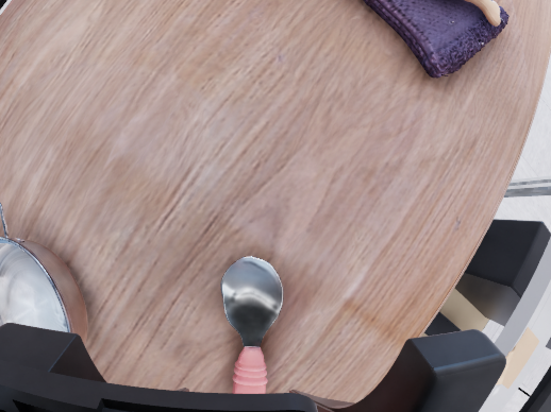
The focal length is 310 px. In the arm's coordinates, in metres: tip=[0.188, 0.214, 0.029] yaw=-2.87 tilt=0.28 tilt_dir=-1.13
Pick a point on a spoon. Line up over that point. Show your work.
Spoon: at (246, 279)
Where the gripper would land: (239, 389)
Gap right in the image ≈ 0.002 m
Gap up in the image ≈ 0.058 m
Image right, in the arm's axes = (cos(yaw), sin(yaw)) = (cos(-2.87), sin(-2.87)) = (-0.963, -0.268)
Image up, in the arm's axes = (-sin(yaw), cos(yaw)) = (0.268, -0.963)
Move = gap right * image right + gap up * image up = 0.002 * (-0.963, -0.268) + 0.058 * (0.268, -0.963) = (0.014, -0.056) m
New position = tip + move = (0.188, 0.214) + (0.014, -0.056) = (0.202, 0.158) m
Length of the move = sqrt(0.014^2 + (-0.056)^2) = 0.058 m
Lined up before the move (within 0.02 m)? 0.058 >= 0.02, so no
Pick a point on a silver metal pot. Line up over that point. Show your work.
Silver metal pot: at (14, 282)
Where the gripper would land: (239, 389)
Gap right in the image ≈ -0.152 m
Gap up in the image ≈ 0.046 m
Image right, in the arm's axes = (cos(yaw), sin(yaw)) = (cos(-2.87), sin(-2.87)) = (-0.963, -0.268)
Image up, in the arm's axes = (-sin(yaw), cos(yaw)) = (0.268, -0.963)
Move = gap right * image right + gap up * image up = -0.152 * (-0.963, -0.268) + 0.046 * (0.268, -0.963) = (0.159, -0.004) m
New position = tip + move = (0.188, 0.214) + (0.159, -0.004) = (0.347, 0.210) m
Length of the move = sqrt(0.159^2 + (-0.004)^2) = 0.159 m
Lined up before the move (within 0.02 m)? 0.159 >= 0.02, so no
